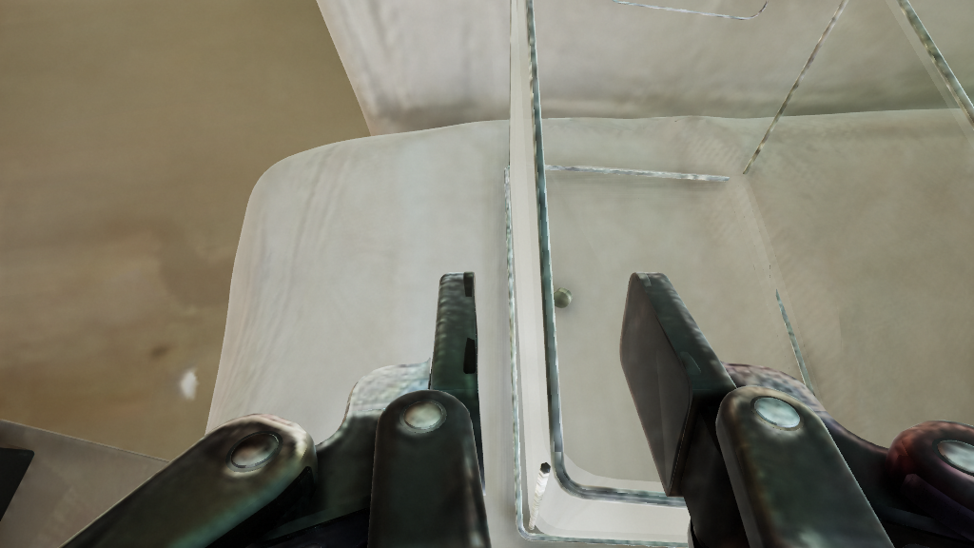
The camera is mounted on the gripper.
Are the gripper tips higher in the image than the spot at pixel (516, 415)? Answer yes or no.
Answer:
Yes.
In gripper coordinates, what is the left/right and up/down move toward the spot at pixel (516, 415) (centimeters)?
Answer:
Shift 0.1 centimeters left and 10.0 centimeters down.
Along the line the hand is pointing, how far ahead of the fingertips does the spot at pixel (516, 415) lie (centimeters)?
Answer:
Around 7.5 centimeters forward.
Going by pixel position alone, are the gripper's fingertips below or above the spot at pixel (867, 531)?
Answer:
In the image, the gripper's fingertips are above the spot at pixel (867, 531).
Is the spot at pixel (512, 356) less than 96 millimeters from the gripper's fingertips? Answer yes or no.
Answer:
No
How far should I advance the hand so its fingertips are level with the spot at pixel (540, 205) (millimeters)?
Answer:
It's 32 millimeters.
